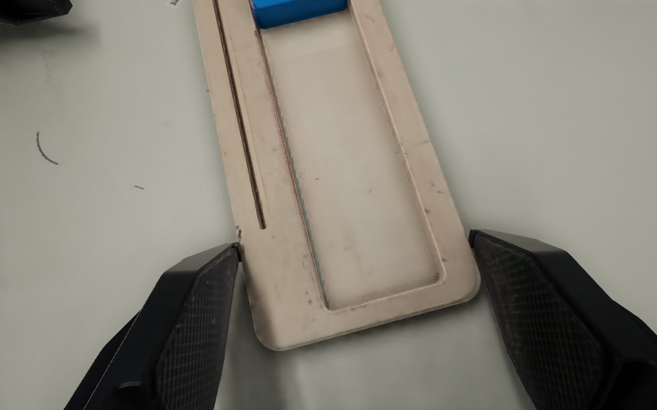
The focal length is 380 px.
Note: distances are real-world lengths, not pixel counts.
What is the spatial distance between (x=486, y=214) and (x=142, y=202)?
107mm

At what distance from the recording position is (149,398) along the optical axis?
5.5cm

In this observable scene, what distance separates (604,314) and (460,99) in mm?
85

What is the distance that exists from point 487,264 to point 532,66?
0.08 meters

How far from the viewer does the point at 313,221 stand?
114mm

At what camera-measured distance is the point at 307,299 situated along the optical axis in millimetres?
103

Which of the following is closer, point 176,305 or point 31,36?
point 176,305

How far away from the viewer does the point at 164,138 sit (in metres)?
0.13

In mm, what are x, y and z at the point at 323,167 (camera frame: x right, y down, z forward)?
(-2, -12, 119)

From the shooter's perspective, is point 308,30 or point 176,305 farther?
point 308,30

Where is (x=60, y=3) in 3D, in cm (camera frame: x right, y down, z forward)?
(-8.8, -6.7, 12.6)

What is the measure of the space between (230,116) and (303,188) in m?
0.03

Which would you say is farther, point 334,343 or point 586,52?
point 586,52

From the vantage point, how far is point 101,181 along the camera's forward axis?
0.405 feet

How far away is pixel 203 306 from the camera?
0.08 meters

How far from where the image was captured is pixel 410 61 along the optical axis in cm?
13.1

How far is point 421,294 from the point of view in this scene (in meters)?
0.10
